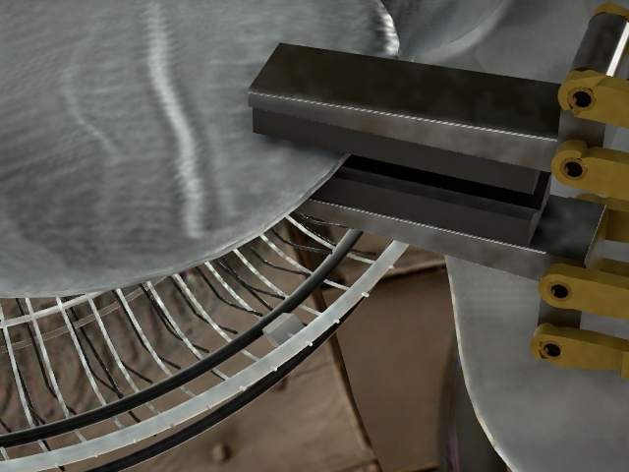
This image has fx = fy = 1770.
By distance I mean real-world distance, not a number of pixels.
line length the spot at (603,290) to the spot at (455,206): 3.8 centimeters
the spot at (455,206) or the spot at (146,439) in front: the spot at (455,206)
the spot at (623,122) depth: 36.8 centimeters
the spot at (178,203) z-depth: 39.7 centimeters
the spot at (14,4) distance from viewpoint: 44.6 centimeters
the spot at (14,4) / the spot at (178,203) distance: 8.4 centimeters
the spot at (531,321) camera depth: 45.5 centimeters
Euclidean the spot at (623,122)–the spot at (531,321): 9.9 centimeters
